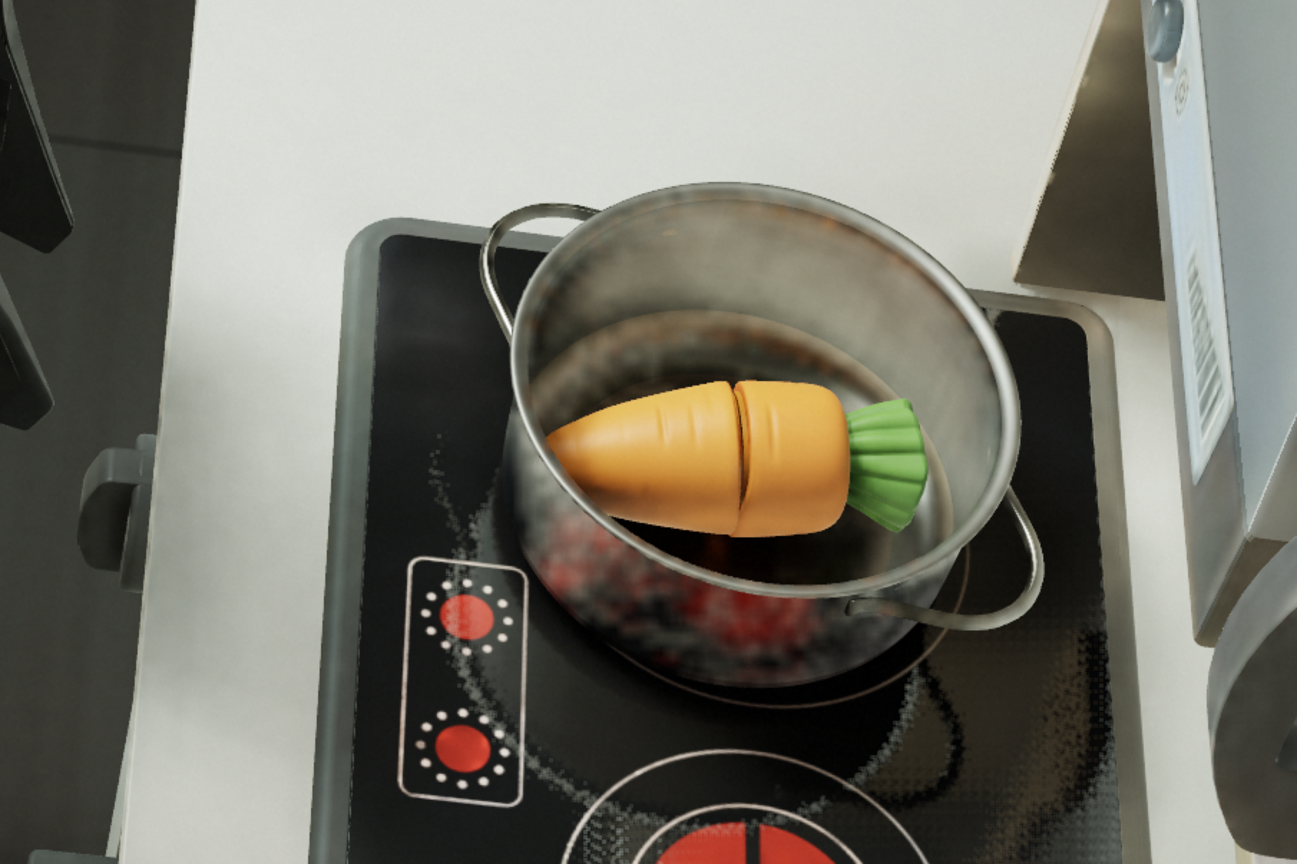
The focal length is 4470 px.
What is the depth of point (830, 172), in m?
1.159
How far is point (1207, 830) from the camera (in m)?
1.053
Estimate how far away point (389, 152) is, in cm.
113.7
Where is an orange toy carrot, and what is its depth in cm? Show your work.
Pixel: (624, 466)
Edge pixels: (637, 399), (663, 525)
Span in the image = √((663 − 637)² + (525 − 399)²) = 129 px
Physical span ≈ 3.0 cm
Distance from the camera = focal length × physical span / span in the image = 4470 × 3.0 / 129 = 104.0 cm
